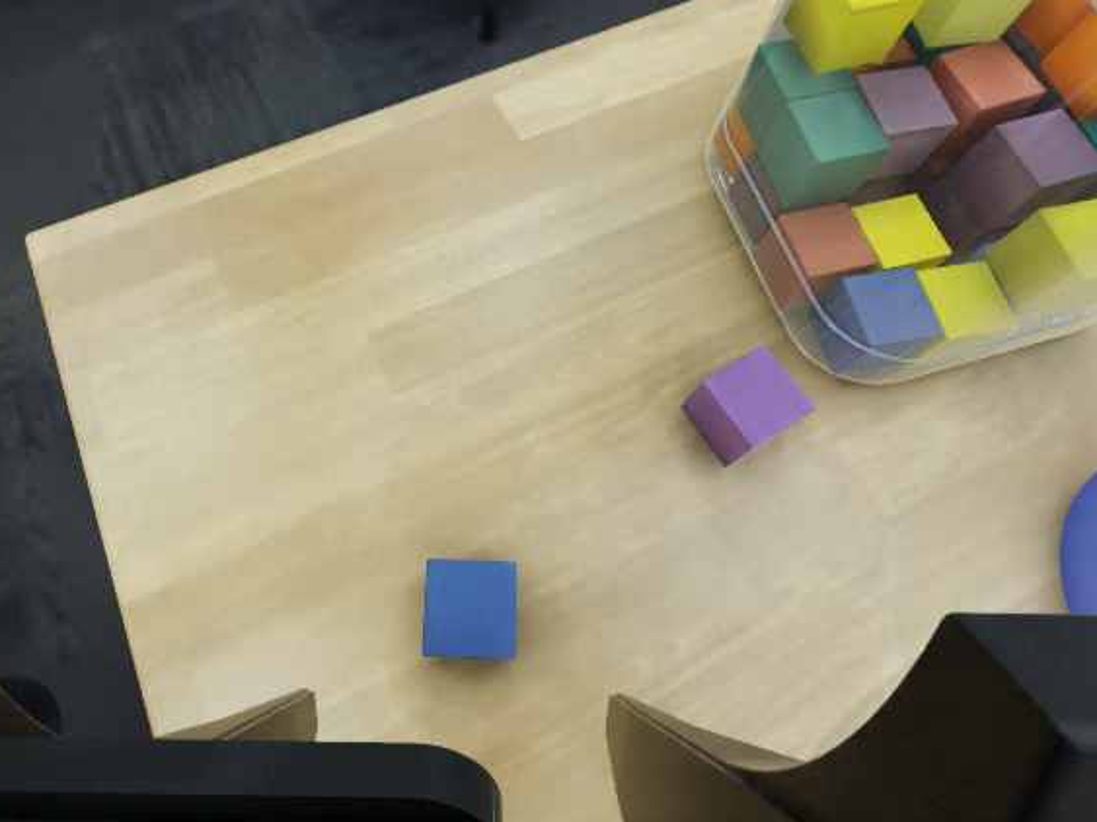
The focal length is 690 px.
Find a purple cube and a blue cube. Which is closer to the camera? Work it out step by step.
Purple cube: at (743, 398), depth ≈ 21.3 cm
Blue cube: at (476, 606), depth ≈ 18.8 cm
Comparison: 18.8 < 21.3
Closer: blue cube
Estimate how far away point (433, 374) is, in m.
0.243
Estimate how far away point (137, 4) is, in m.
1.325
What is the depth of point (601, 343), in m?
0.248
